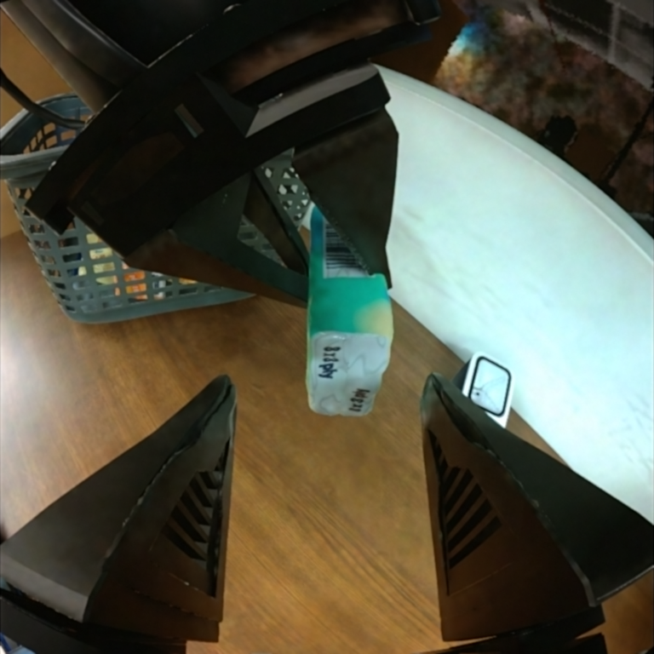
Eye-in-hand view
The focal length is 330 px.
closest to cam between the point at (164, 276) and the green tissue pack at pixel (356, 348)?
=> The green tissue pack at pixel (356, 348).
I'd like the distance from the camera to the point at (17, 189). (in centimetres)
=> 40.3 cm.
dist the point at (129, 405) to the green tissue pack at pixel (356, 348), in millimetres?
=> 366 mm.
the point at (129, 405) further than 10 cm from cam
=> Yes.
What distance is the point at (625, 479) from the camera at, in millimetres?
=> 398 mm.
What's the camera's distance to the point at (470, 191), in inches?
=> 17.7 in.
